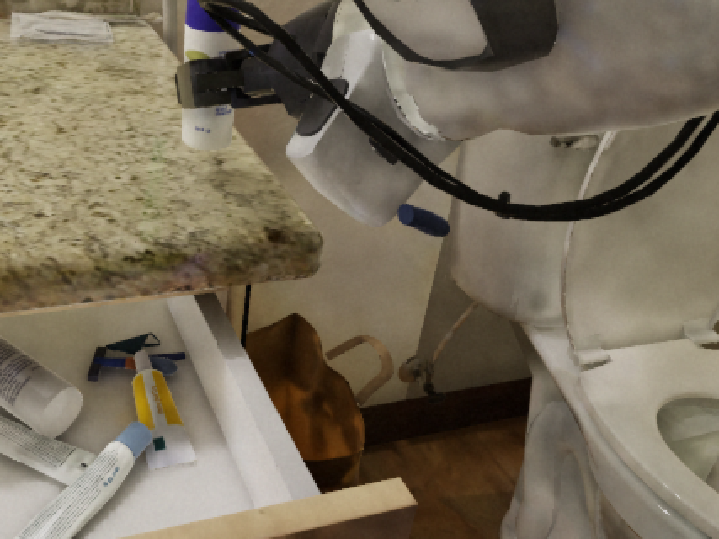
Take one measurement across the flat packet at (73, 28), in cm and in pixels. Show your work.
Actual size ≈ 10.8 cm
Opposite edges: (11, 24), (111, 31)
Apparent size = sqrt((111 - 11)^2 + (31 - 24)^2) = 100 px
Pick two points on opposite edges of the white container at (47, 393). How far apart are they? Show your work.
Actual size ≈ 3.5 cm
Opposite edges: (3, 407), (35, 360)
Apparent size = sqrt((35 - 3)^2 + (407 - 360)^2) = 57 px
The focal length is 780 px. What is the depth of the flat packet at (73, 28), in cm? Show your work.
Depth = focal length * actual size / apparent size = 780 * 10.8 / 100 = 84.2 cm
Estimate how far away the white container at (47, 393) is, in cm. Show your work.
Depth = focal length * actual size / apparent size = 780 * 3.5 / 57 = 47.9 cm
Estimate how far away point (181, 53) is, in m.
1.02
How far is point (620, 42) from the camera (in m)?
0.27
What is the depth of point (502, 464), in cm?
151.1
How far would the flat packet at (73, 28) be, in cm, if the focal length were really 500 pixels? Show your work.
Depth = focal length * actual size / apparent size = 500 * 10.8 / 100 = 54.0 cm
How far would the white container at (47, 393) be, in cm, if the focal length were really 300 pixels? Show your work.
Depth = focal length * actual size / apparent size = 300 * 3.5 / 57 = 18.4 cm
